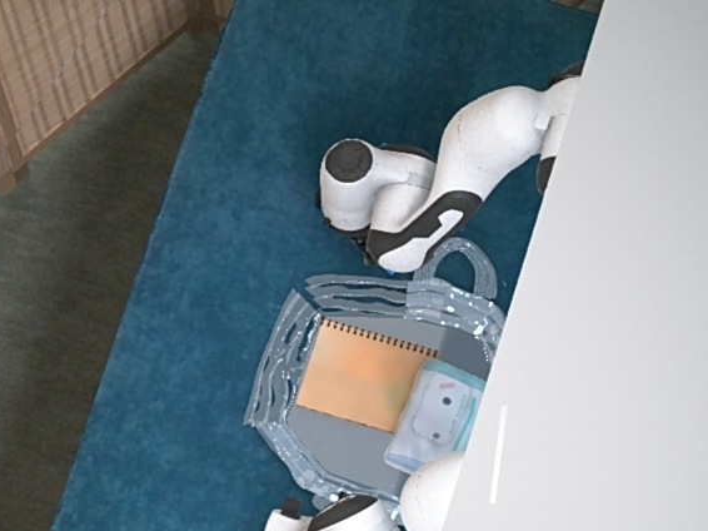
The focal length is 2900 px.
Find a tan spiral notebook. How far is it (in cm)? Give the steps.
Position in the image: (337, 367)
Endpoints: (354, 423), (379, 335)
Apparent size = sqrt((379 - 354)^2 + (423 - 335)^2) = 91 px
True size ≈ 14.7 cm
Depth = focal length * true size / apparent size = 2900 * 14.7 / 91 = 468.5 cm
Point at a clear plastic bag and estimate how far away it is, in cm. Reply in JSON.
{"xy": [364, 470], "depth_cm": 445.4}
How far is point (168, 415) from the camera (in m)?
4.49
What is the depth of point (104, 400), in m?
4.50
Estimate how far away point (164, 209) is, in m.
4.60
